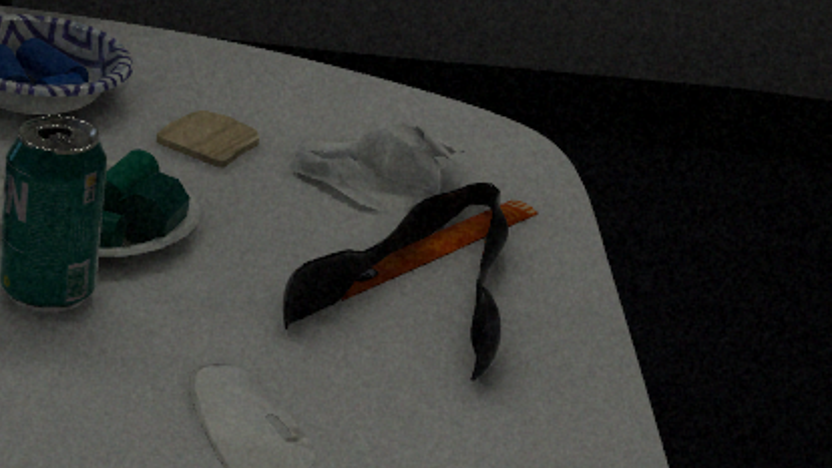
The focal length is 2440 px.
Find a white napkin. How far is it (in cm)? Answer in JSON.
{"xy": [408, 155], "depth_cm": 185.2}
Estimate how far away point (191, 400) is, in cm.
155.7
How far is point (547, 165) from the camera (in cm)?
193.0
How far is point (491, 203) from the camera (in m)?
1.837
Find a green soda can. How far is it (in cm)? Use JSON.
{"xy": [35, 213], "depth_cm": 159.9}
